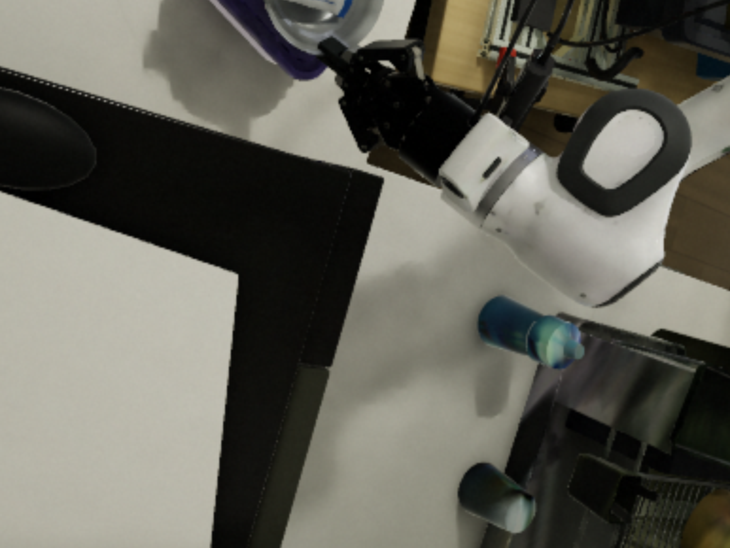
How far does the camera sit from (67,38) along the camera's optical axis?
805 millimetres

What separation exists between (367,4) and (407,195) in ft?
0.95

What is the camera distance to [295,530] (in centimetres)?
110.7

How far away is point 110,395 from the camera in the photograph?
1.769ft

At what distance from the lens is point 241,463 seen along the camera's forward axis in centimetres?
63.8

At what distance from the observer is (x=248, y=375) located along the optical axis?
0.62m

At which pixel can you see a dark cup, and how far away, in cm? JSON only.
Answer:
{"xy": [511, 501], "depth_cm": 120.1}

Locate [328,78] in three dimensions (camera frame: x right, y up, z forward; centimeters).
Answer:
(-4.2, 22.1, 98.3)

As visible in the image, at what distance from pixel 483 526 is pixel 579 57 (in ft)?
2.46

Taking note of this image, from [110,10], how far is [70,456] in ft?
1.54

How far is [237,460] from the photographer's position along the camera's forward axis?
2.084ft

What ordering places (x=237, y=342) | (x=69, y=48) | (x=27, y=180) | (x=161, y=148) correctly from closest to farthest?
1. (x=27, y=180)
2. (x=161, y=148)
3. (x=237, y=342)
4. (x=69, y=48)

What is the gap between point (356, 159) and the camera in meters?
1.03

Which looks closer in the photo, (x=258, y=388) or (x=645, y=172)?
(x=258, y=388)

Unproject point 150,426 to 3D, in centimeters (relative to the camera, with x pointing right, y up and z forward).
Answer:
(-13.8, -9.7, 56.0)

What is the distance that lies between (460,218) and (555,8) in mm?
439

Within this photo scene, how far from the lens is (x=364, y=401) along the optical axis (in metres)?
1.12

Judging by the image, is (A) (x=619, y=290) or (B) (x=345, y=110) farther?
(B) (x=345, y=110)
